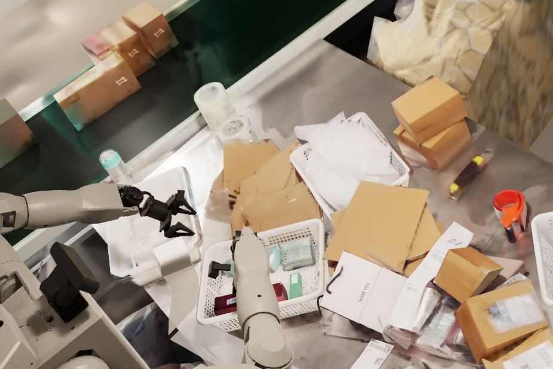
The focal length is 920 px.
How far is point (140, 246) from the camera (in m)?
3.149
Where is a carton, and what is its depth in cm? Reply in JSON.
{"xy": [88, 101], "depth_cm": 382.3}
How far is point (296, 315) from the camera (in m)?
2.758
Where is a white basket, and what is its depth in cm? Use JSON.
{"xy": [552, 283], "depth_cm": 247.3}
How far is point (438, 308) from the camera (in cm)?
252.1
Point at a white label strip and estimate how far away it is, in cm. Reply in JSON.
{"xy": [409, 290], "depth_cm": 251.7}
